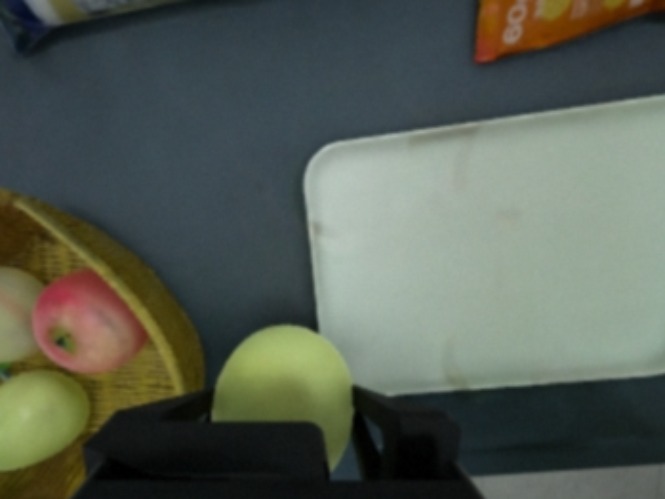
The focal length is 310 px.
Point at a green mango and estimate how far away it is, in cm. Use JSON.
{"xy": [31, 429], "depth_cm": 25.9}
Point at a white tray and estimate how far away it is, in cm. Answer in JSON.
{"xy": [433, 269], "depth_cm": 27.1}
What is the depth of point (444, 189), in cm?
25.6
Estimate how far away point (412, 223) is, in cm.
26.4
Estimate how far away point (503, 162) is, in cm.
24.9
